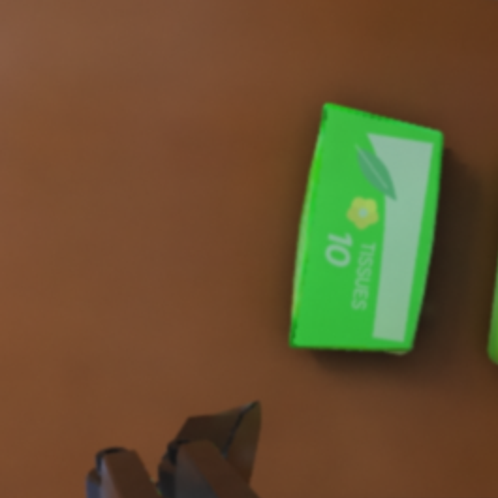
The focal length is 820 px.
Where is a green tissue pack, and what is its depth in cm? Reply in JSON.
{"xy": [337, 252], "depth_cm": 29.0}
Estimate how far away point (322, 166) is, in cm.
28.9
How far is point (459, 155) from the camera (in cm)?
31.3
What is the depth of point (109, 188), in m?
0.301
